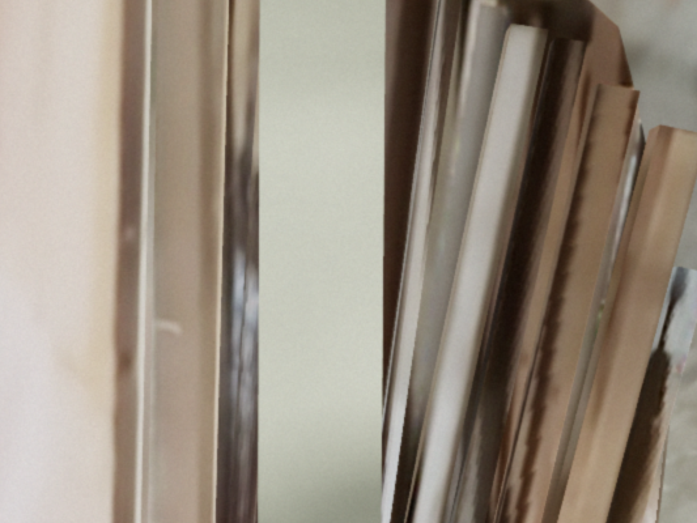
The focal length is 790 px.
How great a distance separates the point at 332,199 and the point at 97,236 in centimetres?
14.9

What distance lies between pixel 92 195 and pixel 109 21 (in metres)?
0.049

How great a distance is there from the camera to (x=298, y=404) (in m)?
0.089

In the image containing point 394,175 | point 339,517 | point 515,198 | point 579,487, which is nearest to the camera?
point 339,517

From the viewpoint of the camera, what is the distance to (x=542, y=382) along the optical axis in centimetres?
31.6

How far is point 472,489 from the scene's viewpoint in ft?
1.032

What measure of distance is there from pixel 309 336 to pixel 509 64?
0.822ft

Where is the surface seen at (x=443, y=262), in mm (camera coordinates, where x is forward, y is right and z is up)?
(334, 39, -1)

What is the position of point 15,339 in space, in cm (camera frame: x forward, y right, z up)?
(22.1, -9.6, -2.2)

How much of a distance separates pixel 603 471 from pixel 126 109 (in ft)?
0.728

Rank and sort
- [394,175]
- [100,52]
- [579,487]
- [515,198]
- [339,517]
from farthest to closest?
[515,198] → [579,487] → [394,175] → [100,52] → [339,517]

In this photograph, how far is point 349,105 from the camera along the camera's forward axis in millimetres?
91

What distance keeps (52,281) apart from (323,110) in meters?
0.156

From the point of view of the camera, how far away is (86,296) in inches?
8.72

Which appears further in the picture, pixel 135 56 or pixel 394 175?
pixel 394 175

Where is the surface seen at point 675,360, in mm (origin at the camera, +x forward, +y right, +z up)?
(325, 129, -40)

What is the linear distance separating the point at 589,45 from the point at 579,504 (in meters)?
0.191

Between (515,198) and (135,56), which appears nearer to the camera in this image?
(135,56)

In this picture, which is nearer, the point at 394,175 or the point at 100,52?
the point at 100,52

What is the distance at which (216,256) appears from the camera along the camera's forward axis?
24.2cm

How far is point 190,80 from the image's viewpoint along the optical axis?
24.4cm

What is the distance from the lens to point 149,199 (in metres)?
0.270

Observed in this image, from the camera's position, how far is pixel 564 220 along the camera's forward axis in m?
0.323
